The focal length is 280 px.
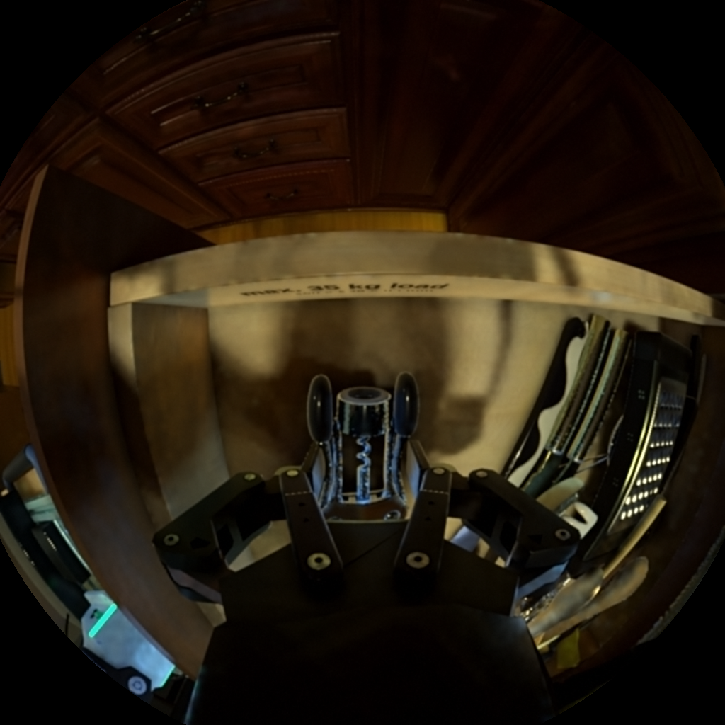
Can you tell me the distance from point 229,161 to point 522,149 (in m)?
0.571

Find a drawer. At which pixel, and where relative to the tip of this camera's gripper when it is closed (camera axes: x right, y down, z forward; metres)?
(189,99), offset (-0.268, -0.458, 0.066)

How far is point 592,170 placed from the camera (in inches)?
7.43

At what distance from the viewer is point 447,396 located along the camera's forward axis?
159mm

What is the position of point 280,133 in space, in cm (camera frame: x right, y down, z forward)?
(-15.3, -43.0, 38.1)

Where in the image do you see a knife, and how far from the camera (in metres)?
(537, 425), 0.153 metres

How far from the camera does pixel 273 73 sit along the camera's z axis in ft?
0.730

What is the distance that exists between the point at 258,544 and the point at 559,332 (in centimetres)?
26.9

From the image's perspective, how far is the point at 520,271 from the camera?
8.4 centimetres

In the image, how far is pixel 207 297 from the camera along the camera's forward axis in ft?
0.346

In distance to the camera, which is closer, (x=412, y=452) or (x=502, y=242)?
(x=502, y=242)

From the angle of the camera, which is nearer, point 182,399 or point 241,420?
point 182,399

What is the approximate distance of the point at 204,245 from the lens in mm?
168

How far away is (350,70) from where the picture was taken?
0.235 m

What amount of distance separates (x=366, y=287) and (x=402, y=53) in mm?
393

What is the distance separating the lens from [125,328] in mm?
86

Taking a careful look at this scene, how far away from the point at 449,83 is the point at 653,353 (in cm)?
43.1

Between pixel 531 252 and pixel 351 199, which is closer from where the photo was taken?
pixel 531 252

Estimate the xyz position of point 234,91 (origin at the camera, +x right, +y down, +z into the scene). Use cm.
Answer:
(-19.2, -40.7, 24.2)
